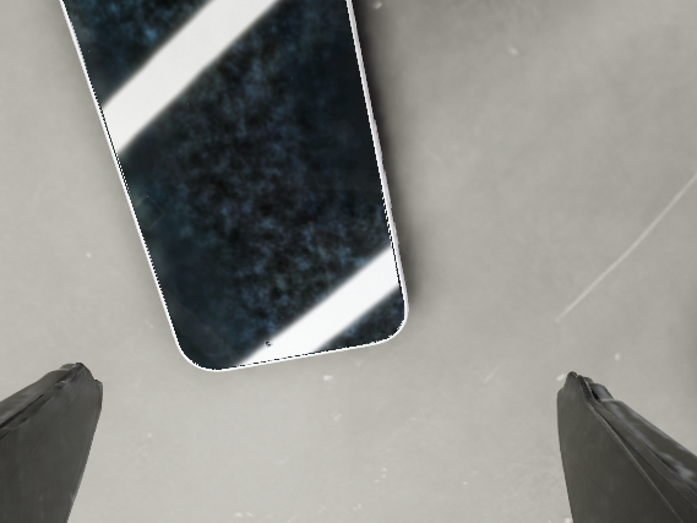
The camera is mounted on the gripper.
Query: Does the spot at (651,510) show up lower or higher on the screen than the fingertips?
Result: lower
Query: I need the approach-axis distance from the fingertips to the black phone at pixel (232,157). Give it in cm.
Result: approx. 7.5 cm
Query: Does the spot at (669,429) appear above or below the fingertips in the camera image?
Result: below
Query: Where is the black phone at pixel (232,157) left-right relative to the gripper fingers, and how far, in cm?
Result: 3.2 cm left
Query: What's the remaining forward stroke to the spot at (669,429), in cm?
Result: approx. 4.4 cm
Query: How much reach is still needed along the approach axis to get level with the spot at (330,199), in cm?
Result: approx. 7.0 cm
